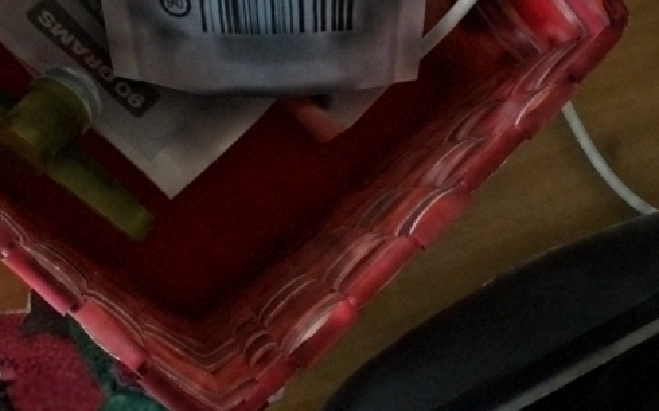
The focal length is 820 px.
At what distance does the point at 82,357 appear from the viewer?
23.7 centimetres

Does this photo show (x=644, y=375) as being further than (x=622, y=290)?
Yes

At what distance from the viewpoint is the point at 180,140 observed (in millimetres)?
199

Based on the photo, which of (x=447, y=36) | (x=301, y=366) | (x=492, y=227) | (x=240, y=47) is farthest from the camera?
(x=492, y=227)

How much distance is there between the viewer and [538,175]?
10.52 inches

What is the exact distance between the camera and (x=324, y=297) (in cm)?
17.8

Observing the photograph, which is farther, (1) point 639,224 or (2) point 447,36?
(2) point 447,36

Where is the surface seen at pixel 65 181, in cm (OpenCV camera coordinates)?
(-5.8, -0.5, 18.0)

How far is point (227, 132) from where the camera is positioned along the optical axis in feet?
0.674

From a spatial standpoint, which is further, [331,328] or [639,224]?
[639,224]

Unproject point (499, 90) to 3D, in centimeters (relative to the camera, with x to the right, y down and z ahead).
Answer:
(4.4, -3.0, 21.2)

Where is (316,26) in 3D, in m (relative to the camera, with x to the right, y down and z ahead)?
(-0.003, -0.041, 0.187)

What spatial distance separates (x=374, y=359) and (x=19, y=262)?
92 mm

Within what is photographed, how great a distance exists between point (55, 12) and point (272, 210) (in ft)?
0.276

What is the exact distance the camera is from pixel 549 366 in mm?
186

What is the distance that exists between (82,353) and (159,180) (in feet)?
0.232

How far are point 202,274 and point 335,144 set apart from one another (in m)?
0.056

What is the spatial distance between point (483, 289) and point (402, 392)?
0.113 feet

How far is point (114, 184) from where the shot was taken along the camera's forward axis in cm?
18.5

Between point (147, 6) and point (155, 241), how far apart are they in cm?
7.9

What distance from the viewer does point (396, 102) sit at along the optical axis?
256 millimetres

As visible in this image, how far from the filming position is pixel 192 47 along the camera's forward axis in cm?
18.6

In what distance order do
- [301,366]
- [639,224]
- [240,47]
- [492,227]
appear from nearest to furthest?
1. [301,366]
2. [240,47]
3. [639,224]
4. [492,227]
